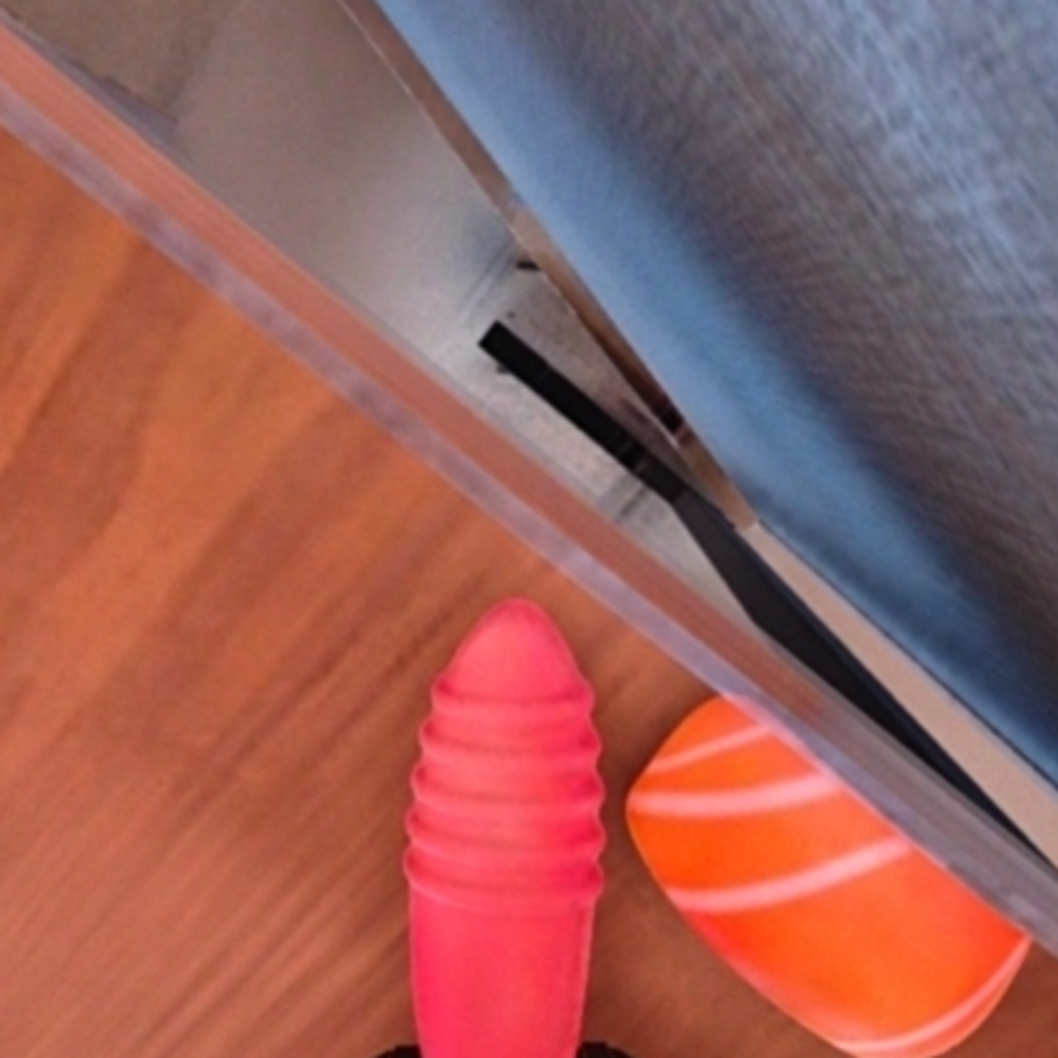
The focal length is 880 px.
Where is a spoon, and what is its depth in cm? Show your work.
Position in the image: (522, 869)
Edges: (411, 958), (589, 958)
Apparent size = 589 - 411 = 178 px
Actual size ~ 2.0 cm
Depth = focal length * actual size / apparent size = 880 * 2.0 / 178 = 9.9 cm
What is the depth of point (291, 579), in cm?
12.6
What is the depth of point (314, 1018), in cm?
14.8
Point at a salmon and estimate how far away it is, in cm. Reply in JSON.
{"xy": [835, 871], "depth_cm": 10.6}
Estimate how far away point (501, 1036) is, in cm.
9.7
